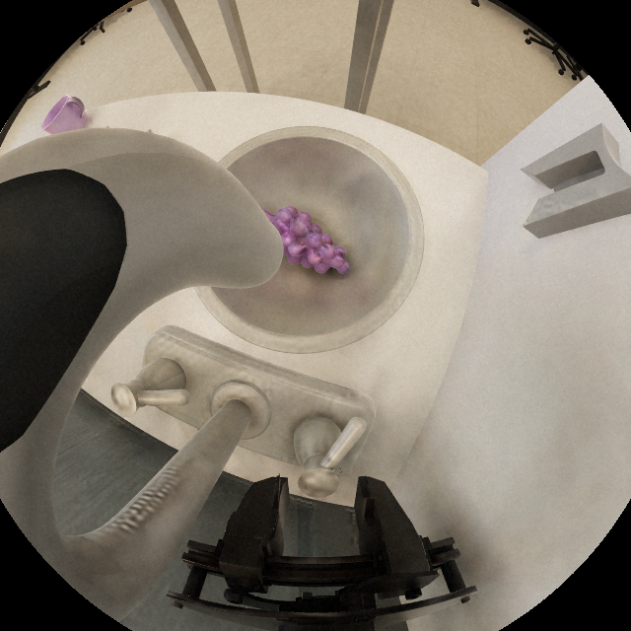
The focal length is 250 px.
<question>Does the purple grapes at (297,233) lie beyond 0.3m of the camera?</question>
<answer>no</answer>
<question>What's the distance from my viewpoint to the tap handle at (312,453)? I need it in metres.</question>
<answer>roughly 0.108m</answer>
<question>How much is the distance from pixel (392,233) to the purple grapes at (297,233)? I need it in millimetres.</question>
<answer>roughly 69mm</answer>
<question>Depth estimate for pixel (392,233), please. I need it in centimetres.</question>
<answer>roughly 17.0cm</answer>
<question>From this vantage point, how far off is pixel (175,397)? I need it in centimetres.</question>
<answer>roughly 9.9cm</answer>
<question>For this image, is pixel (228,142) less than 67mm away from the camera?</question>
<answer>no</answer>
